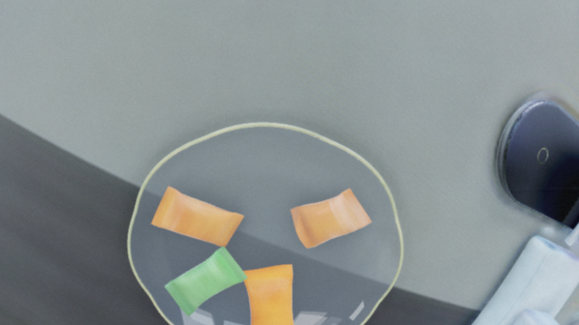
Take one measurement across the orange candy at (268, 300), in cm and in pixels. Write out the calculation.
True size: about 2.7 cm
Endpoints: (249, 303), (292, 298)
Size in pixels = sqrt((292 - 249)^2 + (303 - 298)^2) = 43 px
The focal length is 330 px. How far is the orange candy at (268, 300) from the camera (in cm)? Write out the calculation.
Distance from the camera = focal length * true size / size in pixels = 330 * 2.7 / 43 = 20.7 cm
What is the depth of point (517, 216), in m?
0.192
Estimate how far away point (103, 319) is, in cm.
21.8
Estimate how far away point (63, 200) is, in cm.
19.0
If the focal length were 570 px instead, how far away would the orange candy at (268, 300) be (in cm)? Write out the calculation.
Distance from the camera = focal length * true size / size in pixels = 570 * 2.7 / 43 = 35.8 cm
